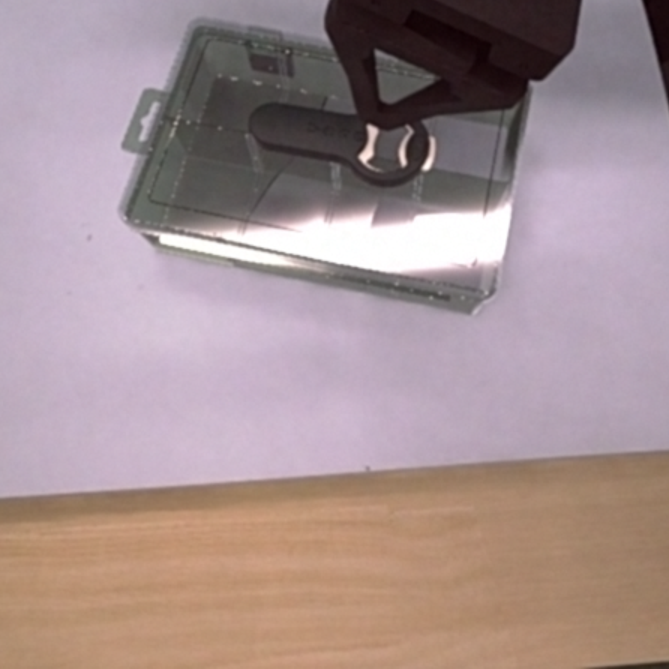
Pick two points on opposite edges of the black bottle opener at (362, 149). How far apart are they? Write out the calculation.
Actual span ≈ 9.6 cm
Edges: (250, 134), (434, 159)
Span in the image = √((434 − 250)² + (159 − 134)²) = 186 px
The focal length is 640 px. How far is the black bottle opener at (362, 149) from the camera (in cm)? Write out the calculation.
Depth = focal length × actual span ÷ span in the image = 640 × 9.6 ÷ 186 = 33.0 cm
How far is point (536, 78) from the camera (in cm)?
18.6
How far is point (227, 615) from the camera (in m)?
0.330
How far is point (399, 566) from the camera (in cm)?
33.8
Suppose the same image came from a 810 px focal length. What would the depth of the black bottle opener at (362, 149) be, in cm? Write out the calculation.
Depth = focal length × actual span ÷ span in the image = 810 × 9.6 ÷ 186 = 41.8 cm
